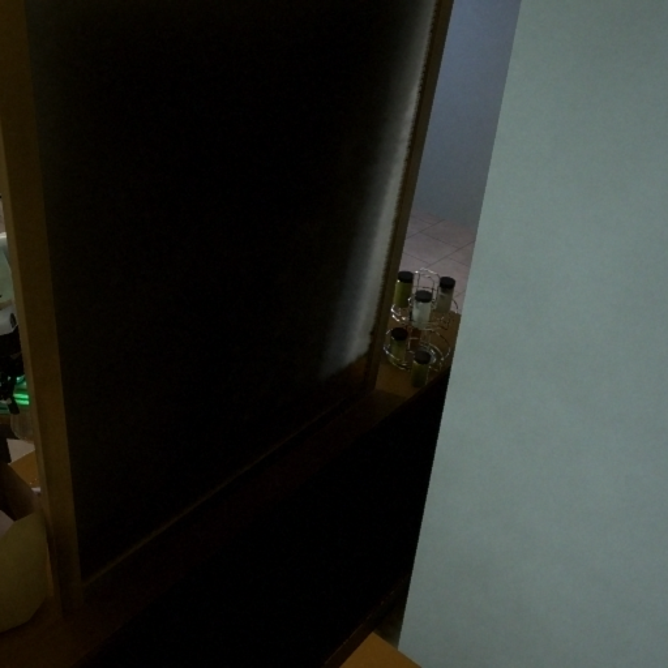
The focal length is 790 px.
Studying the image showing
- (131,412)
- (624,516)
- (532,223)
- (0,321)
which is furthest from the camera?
(624,516)

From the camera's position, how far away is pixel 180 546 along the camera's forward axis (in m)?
1.505

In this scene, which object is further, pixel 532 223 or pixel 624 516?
pixel 624 516

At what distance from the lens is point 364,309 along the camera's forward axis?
1730mm

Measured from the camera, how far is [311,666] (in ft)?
7.133

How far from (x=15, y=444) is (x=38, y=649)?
1804 mm

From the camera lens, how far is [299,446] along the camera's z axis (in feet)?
5.786

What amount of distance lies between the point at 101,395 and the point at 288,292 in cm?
42.0

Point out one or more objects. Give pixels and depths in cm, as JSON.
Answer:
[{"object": "wire spice rack", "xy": [410, 352], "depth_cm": 209.6}]

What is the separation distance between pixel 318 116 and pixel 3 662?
1024mm

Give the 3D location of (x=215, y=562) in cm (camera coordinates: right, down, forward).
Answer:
(-23.0, 44.7, 153.6)

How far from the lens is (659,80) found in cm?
125.6

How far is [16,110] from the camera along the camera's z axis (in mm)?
842

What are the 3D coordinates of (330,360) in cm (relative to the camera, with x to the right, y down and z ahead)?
(-0.7, 5.8, 171.4)

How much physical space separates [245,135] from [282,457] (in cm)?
80.3

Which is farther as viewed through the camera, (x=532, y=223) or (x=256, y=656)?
(x=256, y=656)

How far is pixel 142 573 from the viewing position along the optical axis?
1.445 meters

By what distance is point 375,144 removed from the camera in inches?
57.09
